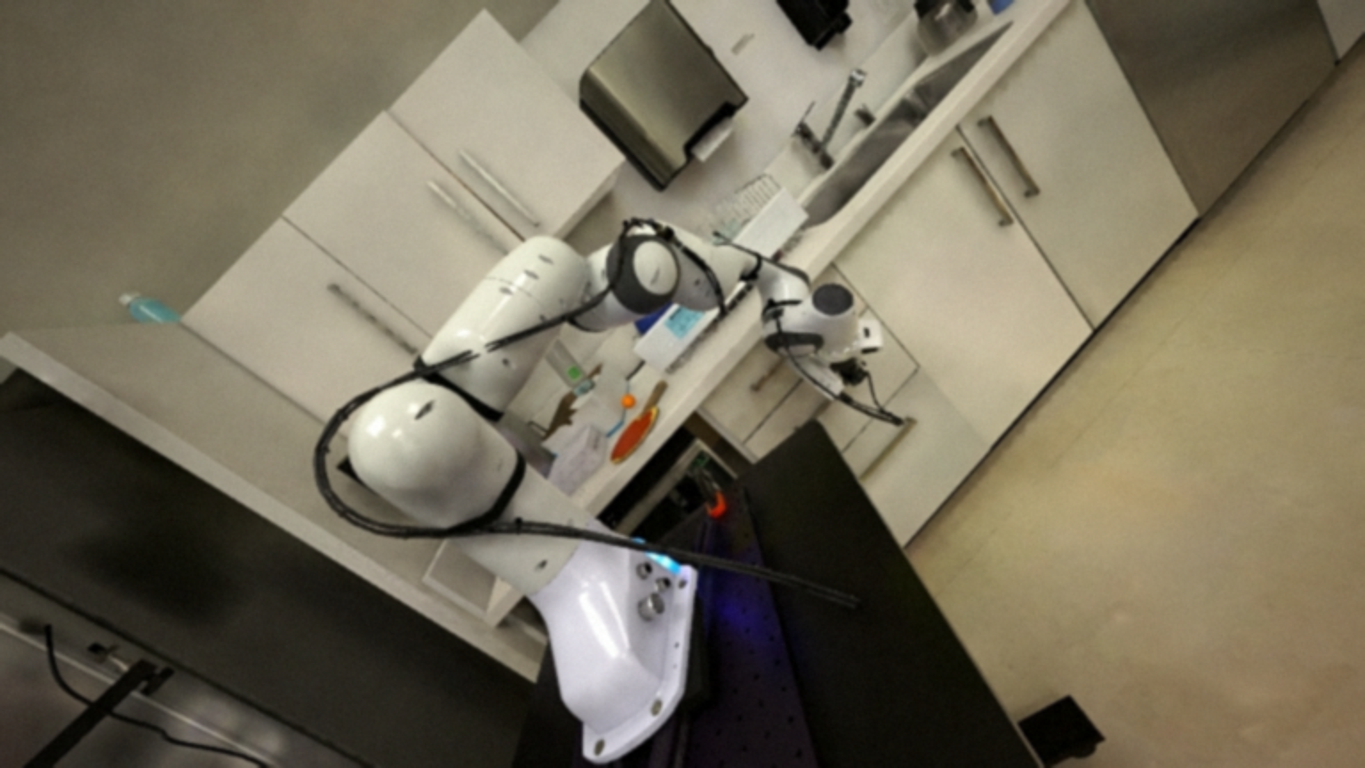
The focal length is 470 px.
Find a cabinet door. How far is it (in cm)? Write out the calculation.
Position in the image: (317, 347)
Opposite edges: (266, 380), (353, 274)
Span in the image = √((353 − 266)² + (380 − 274)²) = 137 px
Physical span ≈ 33.3 cm
Depth = focal length × physical span ÷ span in the image = 470 × 33.3 ÷ 137 = 114.2 cm
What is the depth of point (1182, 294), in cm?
131.3
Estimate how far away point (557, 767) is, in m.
0.570
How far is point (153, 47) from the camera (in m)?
0.920
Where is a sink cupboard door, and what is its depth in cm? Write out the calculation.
Position in the image: (1010, 313)
Opposite edges: (902, 348), (1029, 238)
Span in the image = √((1029 − 902)² + (348 − 238)²) = 168 px
Physical span ≈ 45.0 cm
Depth = focal length × physical span ÷ span in the image = 470 × 45.0 ÷ 168 = 125.9 cm
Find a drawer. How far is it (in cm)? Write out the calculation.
Position in the image: (752, 381)
Opposite edges: (731, 370), (774, 408)
Span in the image = √((774 − 731)² + (408 − 370)²) = 57 px
Physical span ≈ 14.6 cm
Depth = focal length × physical span ÷ span in the image = 470 × 14.6 ÷ 57 = 120.4 cm
